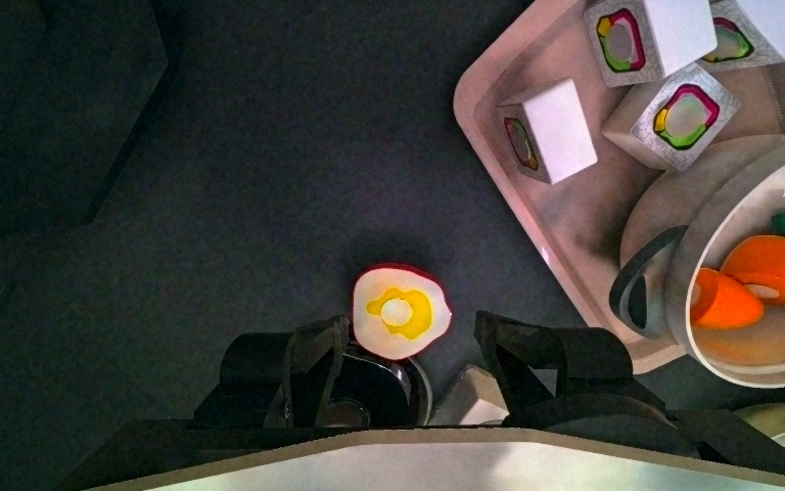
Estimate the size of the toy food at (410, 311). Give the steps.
True size ≈ 5.3 cm
Endpoints: (351, 311), (451, 311)
Apparent size = 451 − 351 = 100 px
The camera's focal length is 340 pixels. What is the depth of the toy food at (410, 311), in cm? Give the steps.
Distance from the camera = focal length × true size / apparent size = 340 × 5.3 / 100 = 18.0 cm
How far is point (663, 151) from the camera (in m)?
0.159
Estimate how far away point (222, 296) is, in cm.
20.2
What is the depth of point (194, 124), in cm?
17.0
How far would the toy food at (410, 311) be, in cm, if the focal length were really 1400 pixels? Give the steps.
Distance from the camera = focal length × true size / apparent size = 1400 × 5.3 / 100 = 74.2 cm
